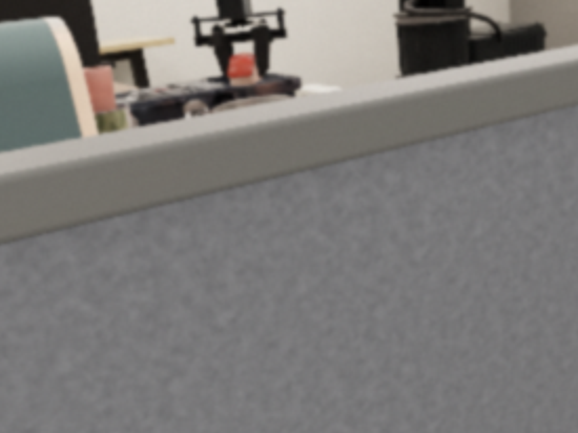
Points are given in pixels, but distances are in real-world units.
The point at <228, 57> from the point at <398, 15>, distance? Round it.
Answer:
Taking depth into account, the point at <228, 57> and the point at <398, 15> are 24 cm apart.
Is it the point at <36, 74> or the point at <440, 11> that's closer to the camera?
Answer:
Of the two, the point at <36, 74> and the point at <440, 11>, the one nearest the camera is the point at <36, 74>.
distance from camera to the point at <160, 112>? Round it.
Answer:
The point at <160, 112> appears at a camera distance of 86 cm.
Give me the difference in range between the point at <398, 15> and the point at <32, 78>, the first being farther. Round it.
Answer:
From the camera, the point at <398, 15> is more distant than the point at <32, 78> by 40 cm.
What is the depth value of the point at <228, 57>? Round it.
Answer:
From the look of it, the point at <228, 57> is 74 cm from the camera.
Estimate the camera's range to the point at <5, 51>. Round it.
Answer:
The point at <5, 51> is at a depth of 43 cm.
